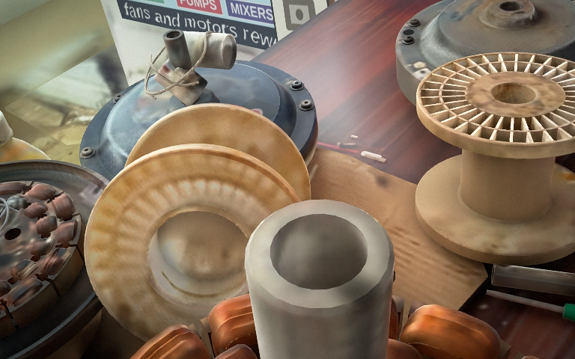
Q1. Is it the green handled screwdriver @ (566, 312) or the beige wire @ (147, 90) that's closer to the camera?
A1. the green handled screwdriver

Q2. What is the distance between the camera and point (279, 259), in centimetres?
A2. 7.2 centimetres

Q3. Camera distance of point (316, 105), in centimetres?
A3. 61.8 centimetres

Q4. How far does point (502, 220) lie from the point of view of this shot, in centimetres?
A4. 45.1 centimetres

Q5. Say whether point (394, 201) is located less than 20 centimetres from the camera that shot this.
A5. no

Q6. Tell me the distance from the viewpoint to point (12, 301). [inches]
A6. 14.0 inches

